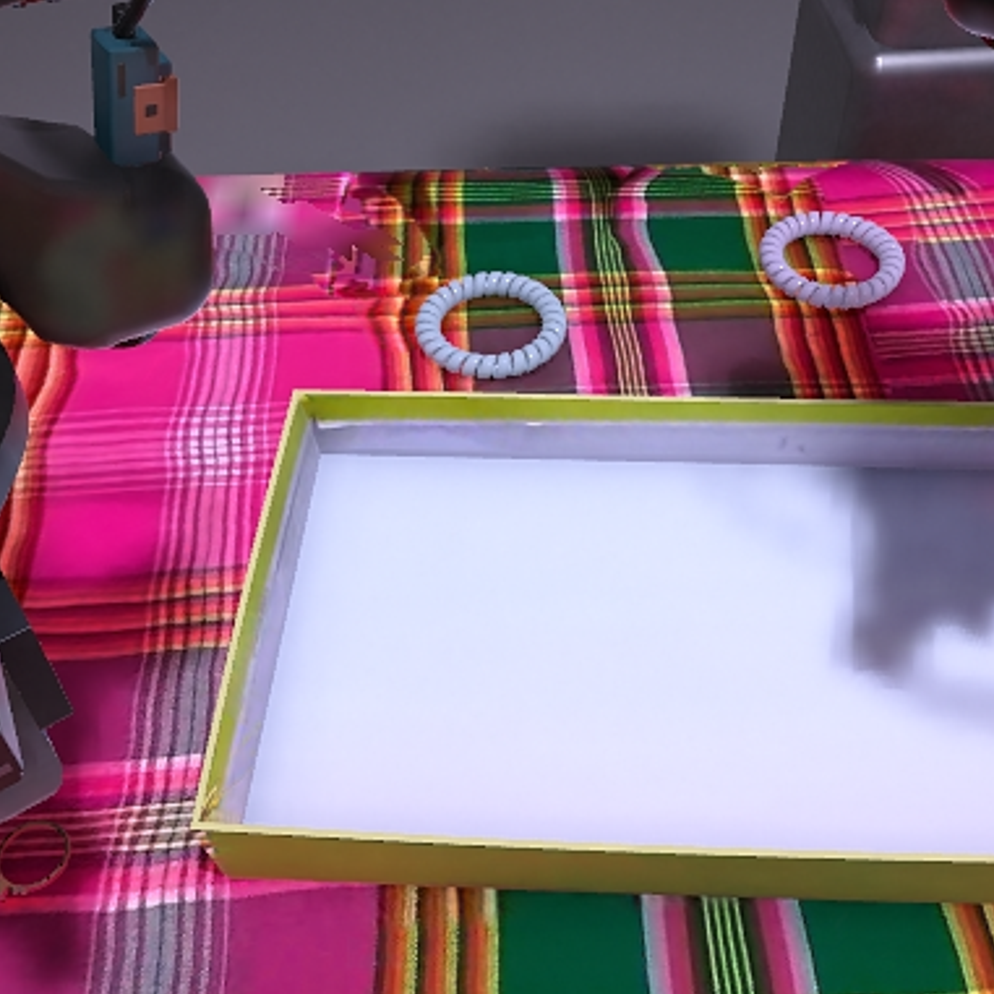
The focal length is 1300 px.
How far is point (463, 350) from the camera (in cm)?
47.0
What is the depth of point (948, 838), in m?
0.352
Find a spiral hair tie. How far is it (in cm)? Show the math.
Pixel: (512, 285)
Endpoints: (415, 324), (566, 324)
Size in pixels = 566 - 415 = 151 px
Physical size ≈ 5.6 cm
Distance from the camera = focal length · physical size / size in pixels = 1300 · 5.6 / 151 = 48.2 cm
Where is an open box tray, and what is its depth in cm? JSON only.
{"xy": [990, 723], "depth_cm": 37.5}
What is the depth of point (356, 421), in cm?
43.1
